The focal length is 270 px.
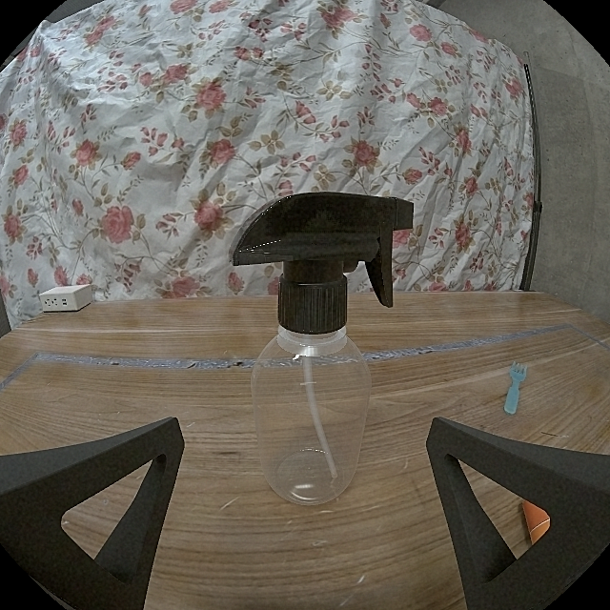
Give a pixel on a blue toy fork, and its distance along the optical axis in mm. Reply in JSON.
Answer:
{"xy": [512, 404], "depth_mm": 206}

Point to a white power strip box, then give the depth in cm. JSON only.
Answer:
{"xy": [79, 296], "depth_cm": 45.6}

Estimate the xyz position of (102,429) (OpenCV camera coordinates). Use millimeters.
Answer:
(-189, 116, 179)

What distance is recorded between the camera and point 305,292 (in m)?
0.10

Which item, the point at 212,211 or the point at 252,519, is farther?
the point at 212,211

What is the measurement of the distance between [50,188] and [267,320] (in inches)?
25.46

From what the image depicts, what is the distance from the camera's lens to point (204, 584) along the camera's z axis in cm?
8.0

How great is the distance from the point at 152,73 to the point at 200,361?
56.8 cm

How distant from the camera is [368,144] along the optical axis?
48.1 cm

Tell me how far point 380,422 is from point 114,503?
0.23 m

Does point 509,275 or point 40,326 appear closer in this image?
point 40,326

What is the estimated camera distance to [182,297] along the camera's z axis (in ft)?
1.77

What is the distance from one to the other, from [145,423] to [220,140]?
0.47 metres

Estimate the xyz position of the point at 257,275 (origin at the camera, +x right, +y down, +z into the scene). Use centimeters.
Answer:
(-9.7, -6.0, 54.0)

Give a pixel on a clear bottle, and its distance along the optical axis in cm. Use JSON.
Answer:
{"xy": [289, 373], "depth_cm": 10.9}

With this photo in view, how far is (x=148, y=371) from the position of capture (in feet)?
0.91

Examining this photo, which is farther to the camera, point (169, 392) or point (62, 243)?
point (62, 243)

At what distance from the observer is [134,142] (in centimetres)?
37.2

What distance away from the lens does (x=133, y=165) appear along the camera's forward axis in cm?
38.7

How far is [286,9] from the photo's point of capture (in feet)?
1.05
